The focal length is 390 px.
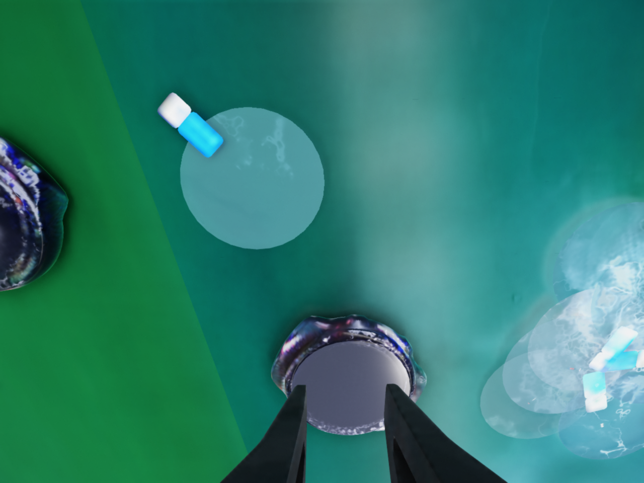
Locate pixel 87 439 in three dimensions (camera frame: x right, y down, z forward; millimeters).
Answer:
(-97, 82, 162)

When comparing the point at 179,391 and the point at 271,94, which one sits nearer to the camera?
the point at 271,94

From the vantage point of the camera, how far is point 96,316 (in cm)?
14.1

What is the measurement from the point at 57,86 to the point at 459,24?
0.375ft

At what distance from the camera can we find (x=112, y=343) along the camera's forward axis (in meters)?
0.145

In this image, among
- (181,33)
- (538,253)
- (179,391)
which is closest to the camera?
(181,33)

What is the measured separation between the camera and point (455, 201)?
12.4cm

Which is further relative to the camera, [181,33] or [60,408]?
[60,408]

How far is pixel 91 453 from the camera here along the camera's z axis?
0.165m

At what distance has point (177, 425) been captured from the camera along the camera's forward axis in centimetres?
16.0

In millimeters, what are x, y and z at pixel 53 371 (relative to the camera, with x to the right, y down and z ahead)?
(-103, 49, 150)

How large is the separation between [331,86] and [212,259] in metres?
0.067

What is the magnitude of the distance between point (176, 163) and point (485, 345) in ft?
0.409

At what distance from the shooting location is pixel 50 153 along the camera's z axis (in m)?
0.120

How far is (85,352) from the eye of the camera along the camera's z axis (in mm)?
147

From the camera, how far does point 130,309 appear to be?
140mm

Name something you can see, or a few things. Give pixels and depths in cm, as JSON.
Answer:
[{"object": "clear film", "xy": [250, 197], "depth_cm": 12.1}, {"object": "round film", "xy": [561, 382], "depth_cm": 14.6}]

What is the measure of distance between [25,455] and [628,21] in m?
0.263
